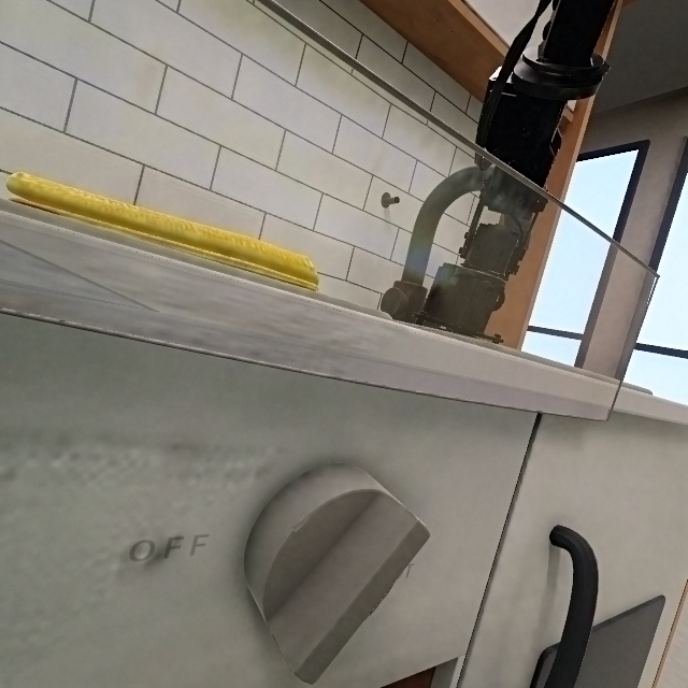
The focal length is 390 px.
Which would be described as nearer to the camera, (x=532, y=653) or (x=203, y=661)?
(x=203, y=661)

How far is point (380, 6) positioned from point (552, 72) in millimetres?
232

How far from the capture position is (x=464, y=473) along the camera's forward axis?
12.9cm

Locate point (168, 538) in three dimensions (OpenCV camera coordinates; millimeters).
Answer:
(-36, 40, 81)

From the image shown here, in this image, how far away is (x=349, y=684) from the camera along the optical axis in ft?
0.389

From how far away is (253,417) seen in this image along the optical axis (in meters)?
0.085

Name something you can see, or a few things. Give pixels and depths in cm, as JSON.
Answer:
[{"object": "gray stove knob", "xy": [312, 548], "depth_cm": 8.5}]

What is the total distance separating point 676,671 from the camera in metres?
1.033

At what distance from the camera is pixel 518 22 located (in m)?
0.377

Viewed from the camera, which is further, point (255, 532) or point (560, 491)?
point (560, 491)

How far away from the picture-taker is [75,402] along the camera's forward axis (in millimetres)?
68

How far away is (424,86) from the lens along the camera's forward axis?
40.9 centimetres

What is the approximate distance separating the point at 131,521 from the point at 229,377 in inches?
1.31

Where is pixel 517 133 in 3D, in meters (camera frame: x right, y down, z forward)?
(0.109, -0.131, 0.243)

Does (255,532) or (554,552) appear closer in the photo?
(255,532)

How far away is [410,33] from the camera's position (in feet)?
1.242

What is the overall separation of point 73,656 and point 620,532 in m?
0.246
